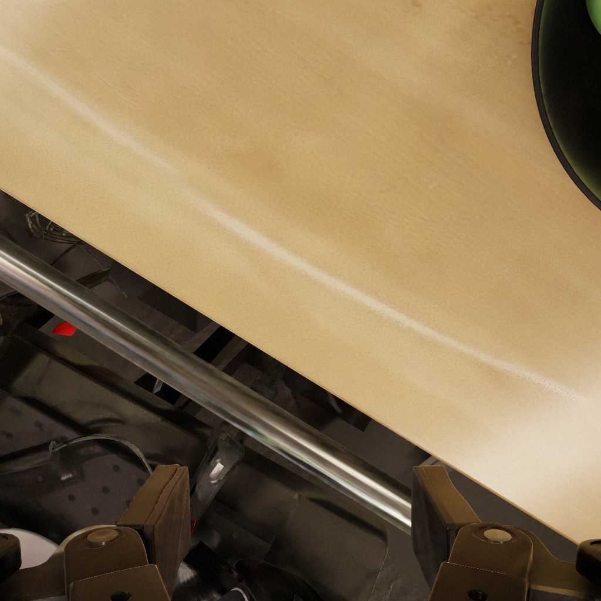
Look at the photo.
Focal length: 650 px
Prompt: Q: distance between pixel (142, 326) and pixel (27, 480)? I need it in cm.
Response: 27.0

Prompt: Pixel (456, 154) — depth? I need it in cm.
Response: 31.7

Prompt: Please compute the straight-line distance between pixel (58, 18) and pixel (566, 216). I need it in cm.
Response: 27.9

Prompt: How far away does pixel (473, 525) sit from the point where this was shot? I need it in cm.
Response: 12.0

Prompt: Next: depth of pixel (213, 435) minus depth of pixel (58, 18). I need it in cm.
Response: 20.3

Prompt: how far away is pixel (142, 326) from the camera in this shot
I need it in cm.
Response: 40.8

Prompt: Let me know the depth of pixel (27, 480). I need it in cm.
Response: 58.2

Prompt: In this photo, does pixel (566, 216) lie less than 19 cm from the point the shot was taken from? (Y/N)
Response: N.

